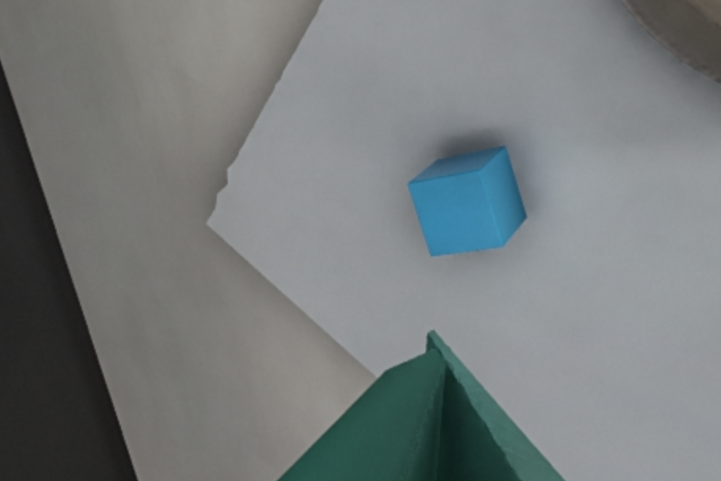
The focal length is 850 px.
Q1. Please tell me the depth of the blue cube at pixel <454, 206> as seen from the camera. Measure in inches.
A1. 8.1

Q2. Which way is the blue cube at pixel <454, 206>, left or right of the gripper jaws?
A2. right

